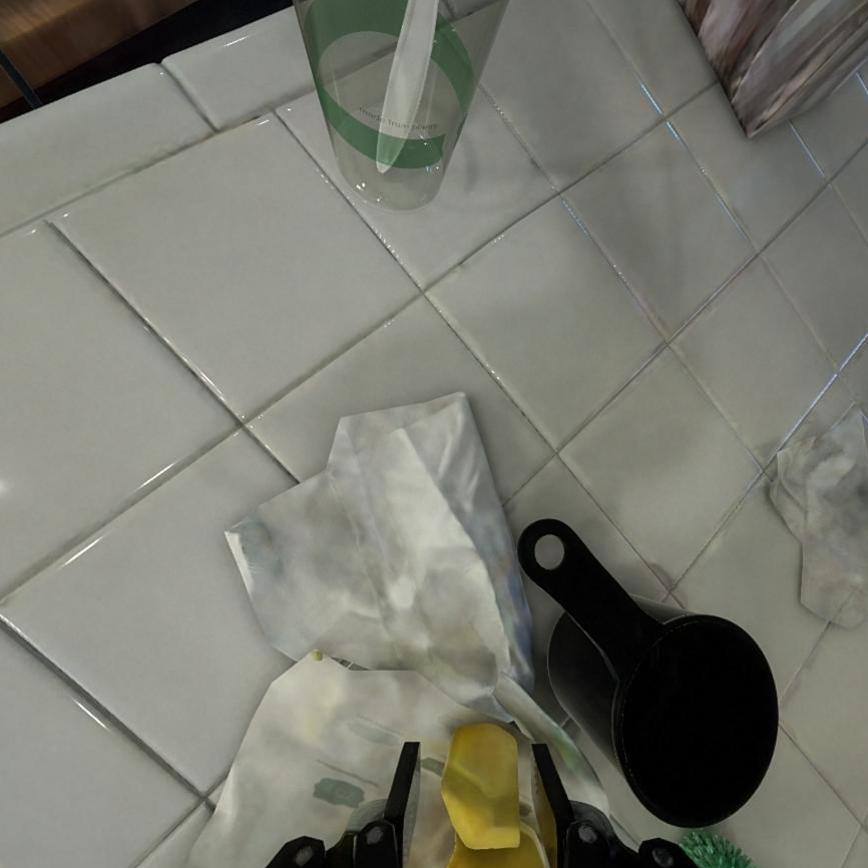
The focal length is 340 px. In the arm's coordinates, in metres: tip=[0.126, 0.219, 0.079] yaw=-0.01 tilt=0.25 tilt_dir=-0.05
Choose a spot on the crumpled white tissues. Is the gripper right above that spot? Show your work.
Crumpled white tissues: pixel (811, 486)
Where the gripper would land: (467, 744)
Gap right in the image ≈ 0.246 m
Gap up in the image ≈ 0.122 m
Image right, in the arm's axes = (cos(yaw), sin(yaw)) = (cos(-0.01), sin(-0.01)) = (1.000, -0.010)
Image up, in the arm's axes = (-sin(yaw), cos(yaw)) = (0.010, 1.000)
Move = gap right × image right + gap up × image up = 0.246 × (1.000, -0.010) + 0.122 × (0.010, 1.000) = (0.247, 0.120) m
Goal = tip + move = (0.126, 0.219) + (0.247, 0.120) = (0.373, 0.339) m
Distance to move = √(0.247² + 0.120²) = 0.275 m
Lined up (within 0.02 m)? 0.275 ≥ 0.02, so no
